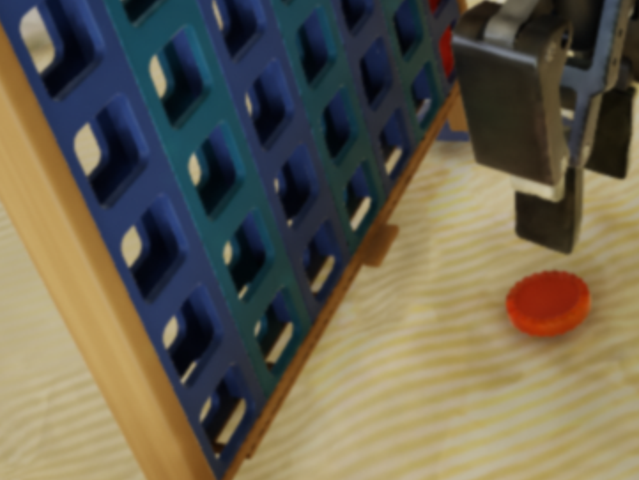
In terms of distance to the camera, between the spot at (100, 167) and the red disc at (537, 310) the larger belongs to the red disc at (537, 310).
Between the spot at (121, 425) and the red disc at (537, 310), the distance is 17.3 centimetres.
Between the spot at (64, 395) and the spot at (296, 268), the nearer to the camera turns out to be the spot at (296, 268).
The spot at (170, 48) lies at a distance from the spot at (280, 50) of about 4.2 centimetres.
